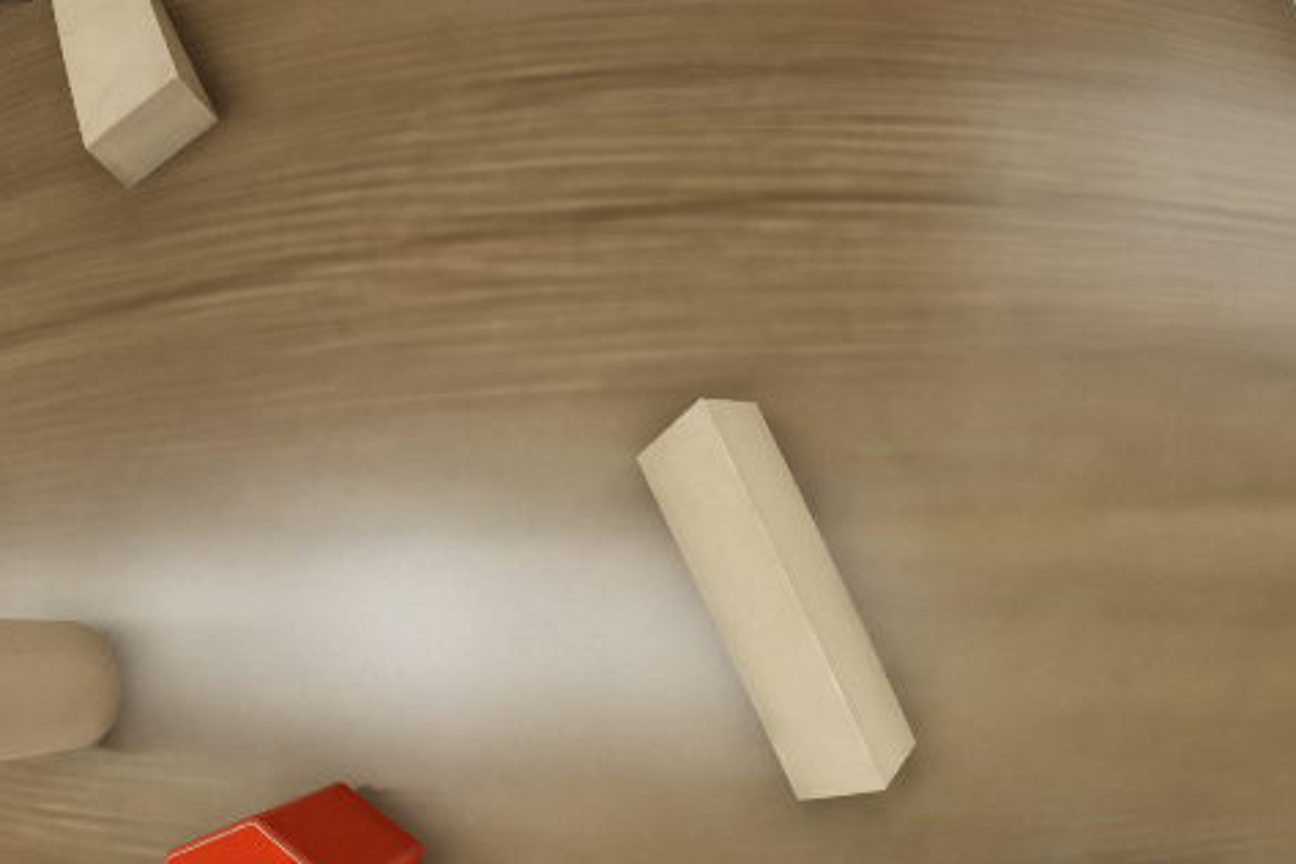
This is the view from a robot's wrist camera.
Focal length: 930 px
Along whichever side is longest, how long is the wooden triangular prism in centimeters? Round it.
8

teleop here, will the wooden triangular prism fit between the pads at 1 cm open? Return a boolean.
false

Estimate the true distance between the wooden block near (135,135) and the wooden triangular prism near (794,652). (in centimeters) Round it.
19

